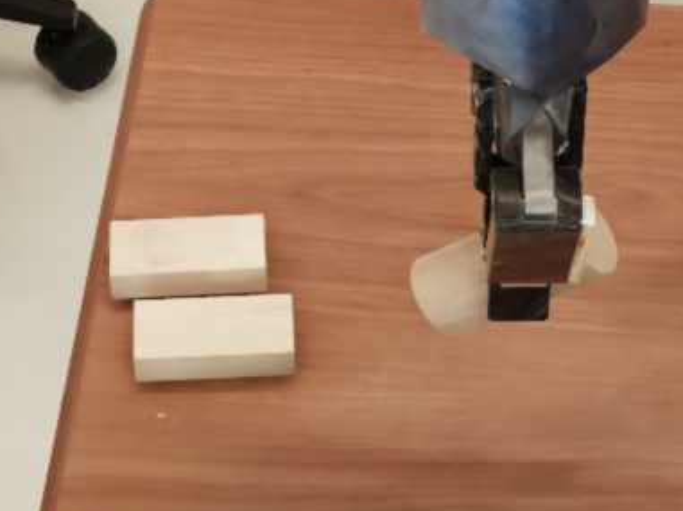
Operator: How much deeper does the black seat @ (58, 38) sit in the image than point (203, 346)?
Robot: About 44.4 in further away.
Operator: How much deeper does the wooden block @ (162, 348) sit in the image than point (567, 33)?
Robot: About 7.3 in further away.
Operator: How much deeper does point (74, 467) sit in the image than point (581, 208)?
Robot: About 6.2 in further away.
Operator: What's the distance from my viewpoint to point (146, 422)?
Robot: The camera is 34.8 in from point (146, 422).
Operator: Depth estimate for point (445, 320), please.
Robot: I'd estimate 32.3 in.
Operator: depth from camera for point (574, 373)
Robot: Roughly 35.3 in from the viewpoint.
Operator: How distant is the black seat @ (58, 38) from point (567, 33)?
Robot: approx 53.3 in
